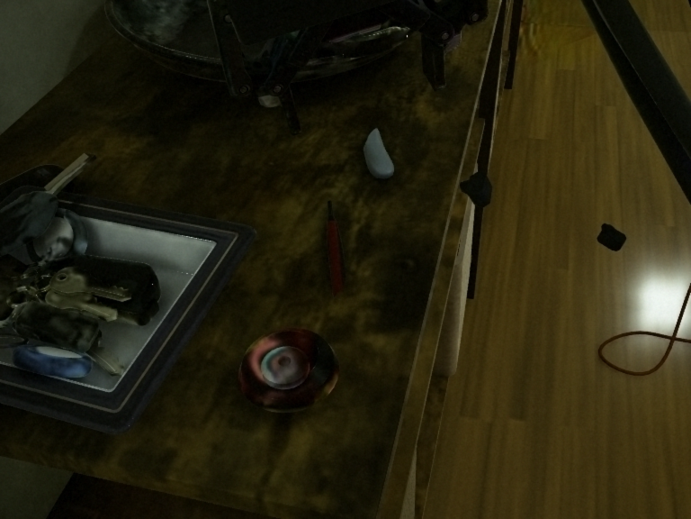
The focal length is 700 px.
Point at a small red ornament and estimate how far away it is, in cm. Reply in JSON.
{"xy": [295, 369], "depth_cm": 31.3}
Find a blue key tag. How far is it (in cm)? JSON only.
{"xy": [62, 361], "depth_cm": 32.3}
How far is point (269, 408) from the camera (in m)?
0.317
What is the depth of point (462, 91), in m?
0.547
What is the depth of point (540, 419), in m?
1.204
